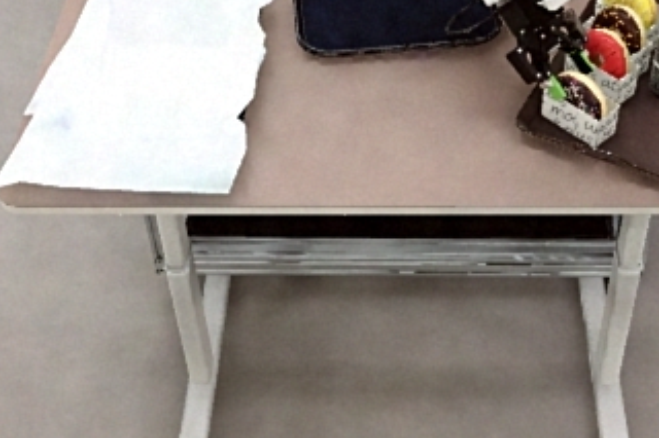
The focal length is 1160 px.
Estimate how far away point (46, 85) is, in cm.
183.1
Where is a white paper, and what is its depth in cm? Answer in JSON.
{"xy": [155, 52], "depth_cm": 192.2}
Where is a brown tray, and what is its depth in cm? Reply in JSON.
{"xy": [651, 142], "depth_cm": 177.5}
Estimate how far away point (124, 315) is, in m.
2.64
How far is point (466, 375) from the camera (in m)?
2.52
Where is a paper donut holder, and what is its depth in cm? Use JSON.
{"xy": [583, 130], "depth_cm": 176.4}
